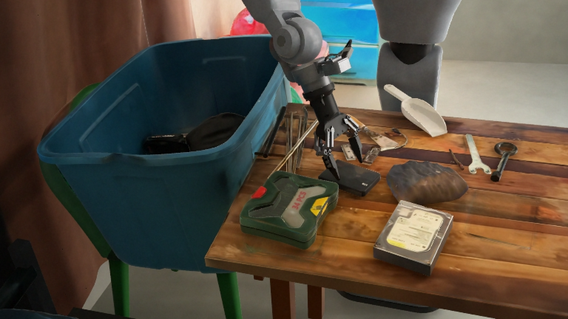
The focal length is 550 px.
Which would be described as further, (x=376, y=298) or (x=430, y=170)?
(x=376, y=298)

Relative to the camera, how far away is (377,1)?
4.637 ft

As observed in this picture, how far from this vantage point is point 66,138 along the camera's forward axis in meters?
1.356

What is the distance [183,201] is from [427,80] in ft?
2.417

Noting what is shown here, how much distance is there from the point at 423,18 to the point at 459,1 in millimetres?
95

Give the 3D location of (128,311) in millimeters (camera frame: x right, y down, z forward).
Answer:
(-475, 464, 1688)

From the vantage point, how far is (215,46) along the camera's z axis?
66.65 inches

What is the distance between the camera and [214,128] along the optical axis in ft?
5.495

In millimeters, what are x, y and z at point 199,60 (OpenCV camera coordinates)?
(-265, -311, 1729)

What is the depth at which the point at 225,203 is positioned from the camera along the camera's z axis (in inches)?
48.10

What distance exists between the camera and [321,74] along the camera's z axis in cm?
111.0

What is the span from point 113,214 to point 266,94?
1.520ft

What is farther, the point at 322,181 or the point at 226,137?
the point at 226,137

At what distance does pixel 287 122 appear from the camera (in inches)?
55.74

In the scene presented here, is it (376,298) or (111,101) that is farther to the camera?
(376,298)

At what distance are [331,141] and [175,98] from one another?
820 millimetres

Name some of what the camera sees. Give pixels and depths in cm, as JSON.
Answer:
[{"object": "white plastic scoop", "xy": [415, 105], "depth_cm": 144.0}, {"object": "steel pin spanner", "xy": [475, 155], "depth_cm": 125.7}, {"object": "internal hard drive", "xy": [422, 237], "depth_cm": 99.2}, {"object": "green tool case", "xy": [285, 203], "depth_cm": 108.4}, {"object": "ring-handled metal rod", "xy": [497, 174], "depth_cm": 116.8}]

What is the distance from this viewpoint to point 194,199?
1.212 meters
